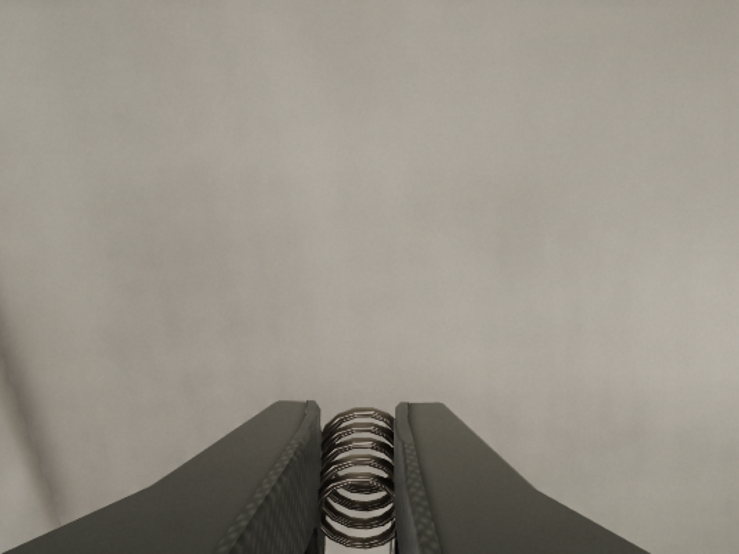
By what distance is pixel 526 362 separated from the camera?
0.128 metres

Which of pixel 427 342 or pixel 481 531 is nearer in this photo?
pixel 481 531

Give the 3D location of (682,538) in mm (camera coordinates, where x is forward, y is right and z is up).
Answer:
(140, 48, -40)

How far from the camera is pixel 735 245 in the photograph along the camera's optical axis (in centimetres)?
12.0

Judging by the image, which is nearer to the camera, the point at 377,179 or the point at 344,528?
the point at 377,179

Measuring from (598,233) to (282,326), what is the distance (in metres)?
0.044

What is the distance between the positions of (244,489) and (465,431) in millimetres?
25

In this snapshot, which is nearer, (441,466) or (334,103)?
(441,466)

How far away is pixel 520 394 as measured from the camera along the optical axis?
13.1 cm

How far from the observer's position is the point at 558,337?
0.415 ft

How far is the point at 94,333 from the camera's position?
12.8 centimetres

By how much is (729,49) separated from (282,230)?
0.060m

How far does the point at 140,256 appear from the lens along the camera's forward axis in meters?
0.123

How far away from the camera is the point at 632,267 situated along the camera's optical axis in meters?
0.122

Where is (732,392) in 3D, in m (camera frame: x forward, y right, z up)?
(0.130, 0.051, -0.016)

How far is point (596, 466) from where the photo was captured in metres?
0.135

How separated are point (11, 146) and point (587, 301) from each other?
0.077 metres
